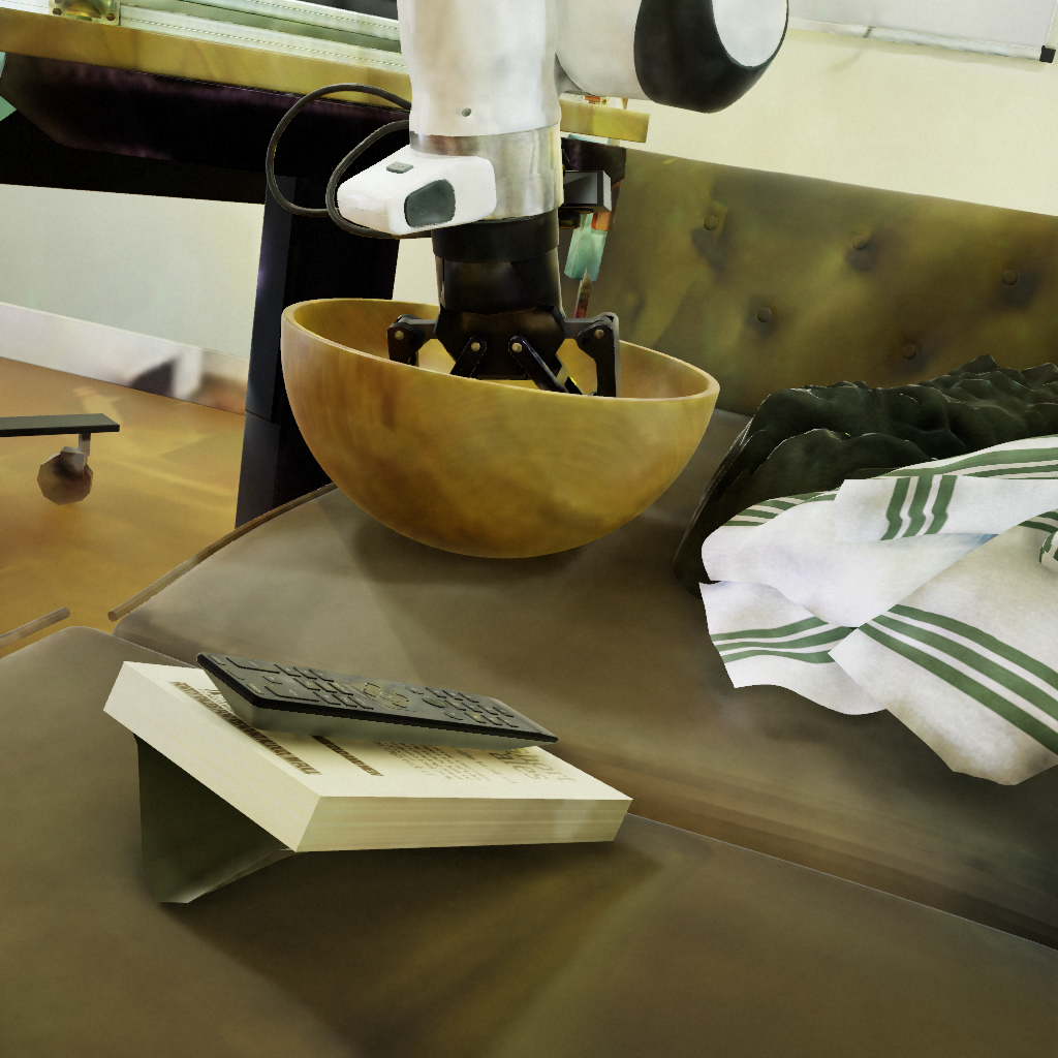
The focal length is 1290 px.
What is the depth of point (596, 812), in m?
0.568
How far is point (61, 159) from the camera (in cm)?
128.3
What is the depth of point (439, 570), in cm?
80.5
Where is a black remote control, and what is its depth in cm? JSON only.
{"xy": [483, 718], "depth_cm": 56.6}
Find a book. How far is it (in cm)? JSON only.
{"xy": [248, 803], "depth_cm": 45.1}
